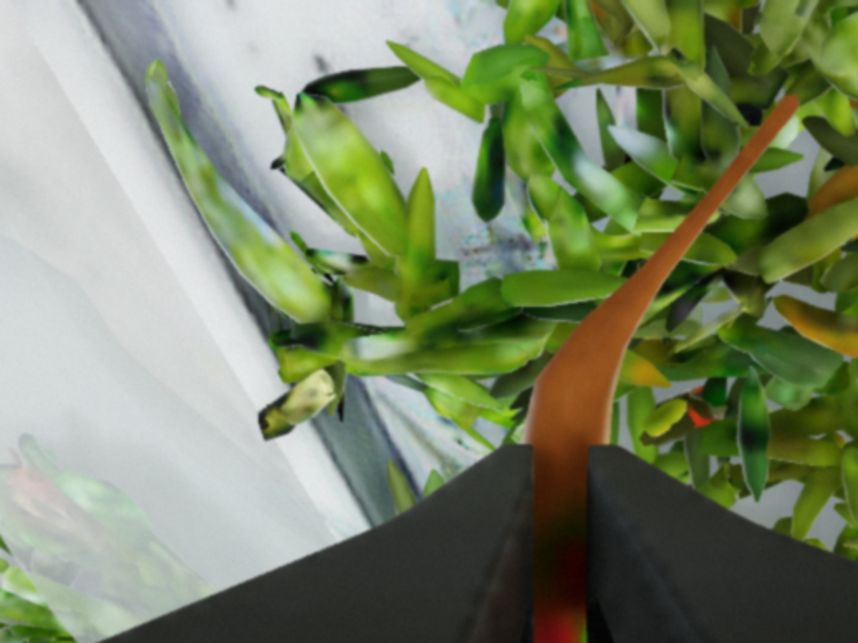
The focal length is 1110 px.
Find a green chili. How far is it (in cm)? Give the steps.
Location: (300, 285)
Edges: (160, 129), (317, 322)
Apparent size = √((317 − 160)² + (322 − 129)²) = 249 px
Actual size ≈ 4.9 cm
Depth = focal length × actual size / apparent size = 1110 × 4.9 / 249 = 21.8 cm
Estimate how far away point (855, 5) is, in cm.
19.0
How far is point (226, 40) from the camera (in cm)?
23.9
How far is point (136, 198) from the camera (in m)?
0.234
